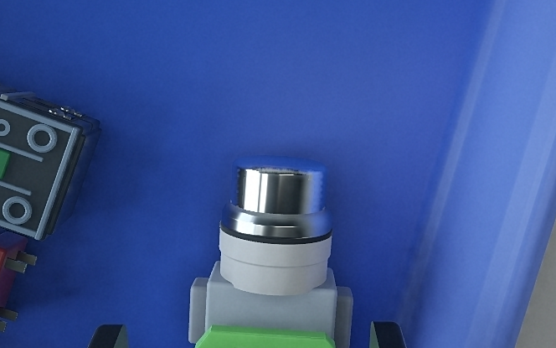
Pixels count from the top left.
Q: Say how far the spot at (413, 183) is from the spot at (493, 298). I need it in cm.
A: 4.2 cm
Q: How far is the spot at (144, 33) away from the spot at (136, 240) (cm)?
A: 6.1 cm
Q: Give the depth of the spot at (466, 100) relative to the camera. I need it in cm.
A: 18.3 cm
